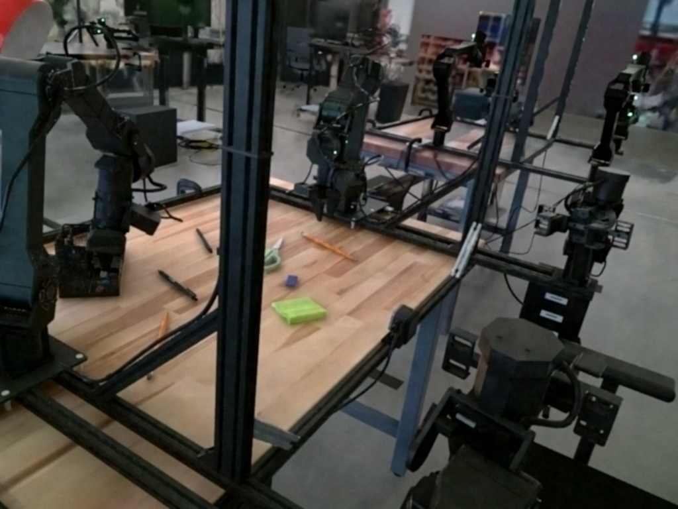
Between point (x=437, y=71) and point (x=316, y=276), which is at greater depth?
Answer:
point (x=437, y=71)
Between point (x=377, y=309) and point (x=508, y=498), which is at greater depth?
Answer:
point (x=377, y=309)
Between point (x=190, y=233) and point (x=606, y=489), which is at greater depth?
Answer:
point (x=190, y=233)
